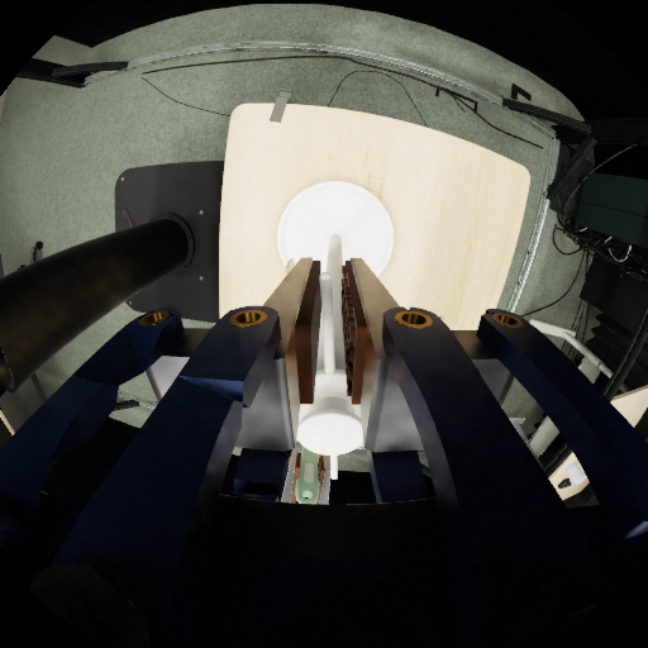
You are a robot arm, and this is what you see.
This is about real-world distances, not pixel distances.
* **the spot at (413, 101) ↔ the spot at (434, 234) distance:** 77.5 cm
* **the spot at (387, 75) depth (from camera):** 72.2 cm
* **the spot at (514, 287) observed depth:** 109.8 cm
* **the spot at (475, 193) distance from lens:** 42.2 cm
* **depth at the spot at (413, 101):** 77.3 cm
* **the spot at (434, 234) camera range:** 46.5 cm
